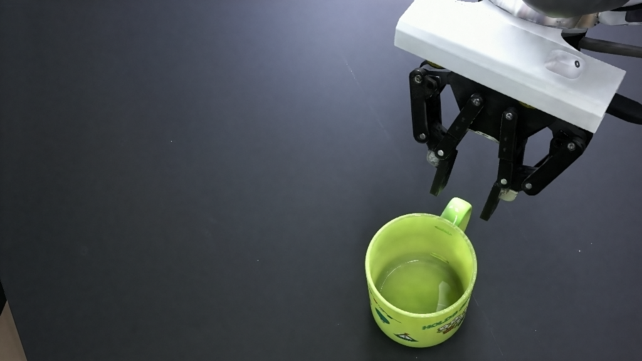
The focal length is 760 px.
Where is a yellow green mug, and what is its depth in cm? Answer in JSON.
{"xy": [425, 256], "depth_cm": 67.8}
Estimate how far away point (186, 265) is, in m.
0.709
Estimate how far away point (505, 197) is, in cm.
58.9
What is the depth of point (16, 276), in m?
0.721
